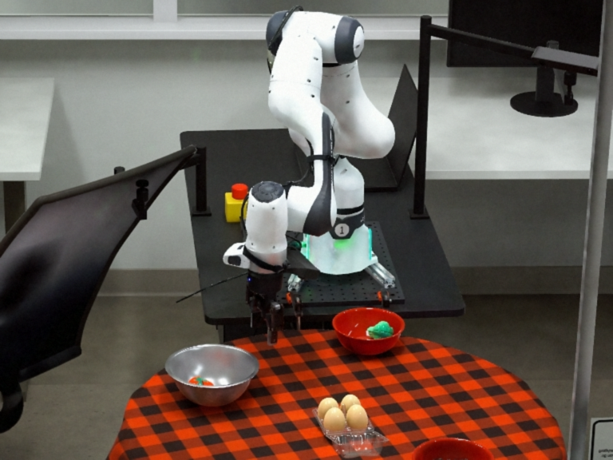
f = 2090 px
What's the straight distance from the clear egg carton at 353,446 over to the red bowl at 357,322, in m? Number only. 0.61
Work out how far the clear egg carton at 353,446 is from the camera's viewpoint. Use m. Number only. 4.17
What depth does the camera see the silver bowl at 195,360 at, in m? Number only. 4.50
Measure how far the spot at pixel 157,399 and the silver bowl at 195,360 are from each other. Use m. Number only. 0.13
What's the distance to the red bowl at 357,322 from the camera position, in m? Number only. 4.73
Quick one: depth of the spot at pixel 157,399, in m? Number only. 4.43
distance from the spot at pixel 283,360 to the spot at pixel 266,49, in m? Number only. 1.89
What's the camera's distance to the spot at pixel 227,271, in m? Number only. 4.99
